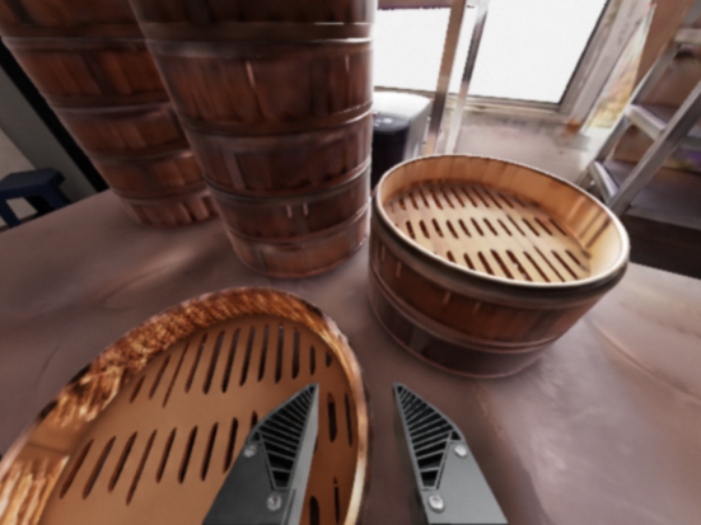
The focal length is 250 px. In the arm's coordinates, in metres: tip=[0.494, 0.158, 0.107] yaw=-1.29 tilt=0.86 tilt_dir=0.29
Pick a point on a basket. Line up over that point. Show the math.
Basket: pixel (532, 314)
Going straight down, the gripper lands at: (364, 408)
Gap right in the picture ≈ 0.110 m
Gap up in the picture ≈ 0.041 m
Picture right, in the arm's axes = (cos(yaw), sin(yaw)) = (cos(-1.29), sin(-1.29)) = (0.277, -0.961)
Picture up, in the arm's axes = (-sin(yaw), cos(yaw)) = (0.961, 0.277)
Move = gap right * picture right + gap up * picture up = 0.110 * (0.277, -0.961) + 0.041 * (0.961, 0.277) = (0.070, -0.094) m
Goal = tip + move = (0.494, 0.158) + (0.070, -0.094) = (0.564, 0.064) m
Length of the move = sqrt(0.070^2 + (-0.094)^2) = 0.117 m
Lined up before the move (within 0.02 m)? 0.117 >= 0.02, so no
